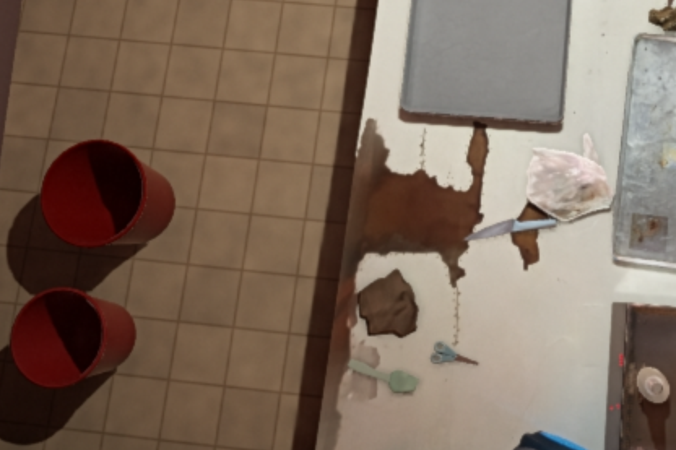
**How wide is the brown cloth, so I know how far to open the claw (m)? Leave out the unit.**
0.16

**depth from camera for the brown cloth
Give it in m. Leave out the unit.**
2.92

